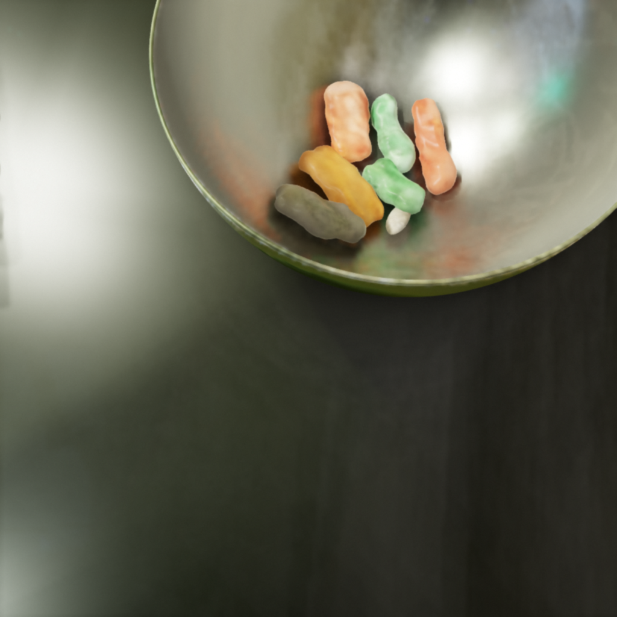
**How far into the scene is the yellow-orange gummy sweet @ (x=363, y=200), counting from the camera? In mm, please.**
184 mm

**how far away is the white seed @ (x=399, y=217) from the camera in this shot
In mm, please.**
184 mm

**I want to know how far the pale green gummy sweet @ (x=382, y=110) is from the camera. In mm, please.**
195 mm

**Tell me the distance from the viewpoint to the orange-pink gummy sweet @ (x=426, y=134). In mm, please.**
191 mm

**I need the actual distance from the pale green gummy sweet @ (x=382, y=110) to the yellow-orange gummy sweet @ (x=363, y=200), not the on-screen one. In mm, please.**
33 mm

**What distance separates the peach gummy sweet @ (x=353, y=128) from the orange-pink gummy sweet @ (x=426, y=134)? In mm, please.**
23 mm

